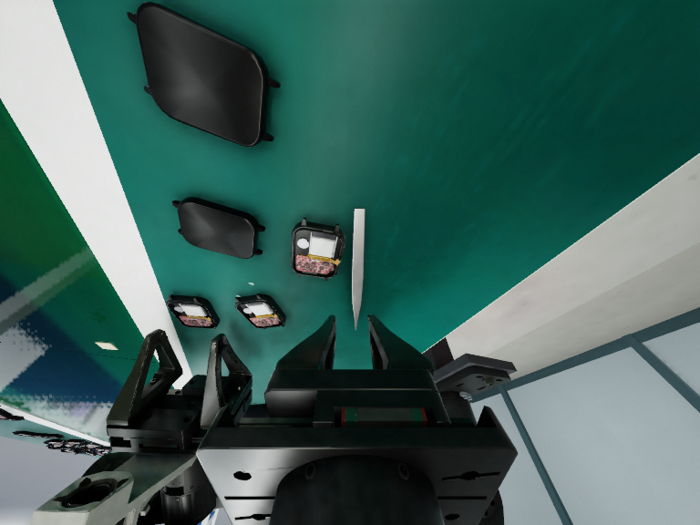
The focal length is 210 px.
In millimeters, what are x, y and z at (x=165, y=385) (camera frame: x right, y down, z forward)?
(-193, 128, 214)

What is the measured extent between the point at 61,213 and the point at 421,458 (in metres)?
0.255

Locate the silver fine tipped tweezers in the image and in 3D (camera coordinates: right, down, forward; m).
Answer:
(360, 217), at (0.007, -0.030, 0.136)

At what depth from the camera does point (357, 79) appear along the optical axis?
0.304 feet

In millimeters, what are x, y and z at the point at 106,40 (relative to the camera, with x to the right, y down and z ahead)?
(-101, -92, 85)

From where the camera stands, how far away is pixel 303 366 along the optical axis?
89mm

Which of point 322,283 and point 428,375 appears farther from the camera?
point 322,283

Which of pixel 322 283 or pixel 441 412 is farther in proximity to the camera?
pixel 322 283

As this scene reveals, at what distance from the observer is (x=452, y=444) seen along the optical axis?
0.206ft

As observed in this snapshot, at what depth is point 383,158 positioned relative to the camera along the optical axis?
4.51 inches

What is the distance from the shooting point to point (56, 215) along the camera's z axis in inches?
5.66

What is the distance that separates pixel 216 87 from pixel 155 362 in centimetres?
39.7

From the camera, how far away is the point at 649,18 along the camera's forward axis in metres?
0.080

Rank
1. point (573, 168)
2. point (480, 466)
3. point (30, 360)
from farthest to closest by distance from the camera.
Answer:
point (30, 360)
point (573, 168)
point (480, 466)

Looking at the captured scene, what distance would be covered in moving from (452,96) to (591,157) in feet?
0.294

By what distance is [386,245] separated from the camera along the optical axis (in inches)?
6.13

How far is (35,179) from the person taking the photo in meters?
0.127

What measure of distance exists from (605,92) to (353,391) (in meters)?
0.174
